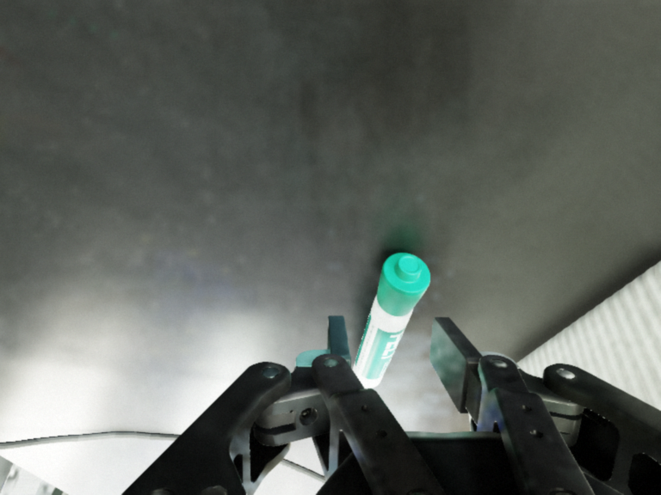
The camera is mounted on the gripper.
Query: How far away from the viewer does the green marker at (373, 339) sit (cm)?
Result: Looking through the camera, the green marker at (373, 339) is about 18.3 cm away.
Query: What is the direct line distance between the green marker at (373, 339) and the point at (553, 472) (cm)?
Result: Going straight from the green marker at (373, 339) to the point at (553, 472) covers 11.1 cm.
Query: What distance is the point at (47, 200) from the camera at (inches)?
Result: The point at (47, 200) has a depth from the camera of 5.2 in.
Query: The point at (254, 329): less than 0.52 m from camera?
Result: Yes
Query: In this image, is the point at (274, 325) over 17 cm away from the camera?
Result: Yes
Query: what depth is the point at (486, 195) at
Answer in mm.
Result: The distance between the lens and the point at (486, 195) is 129 mm.
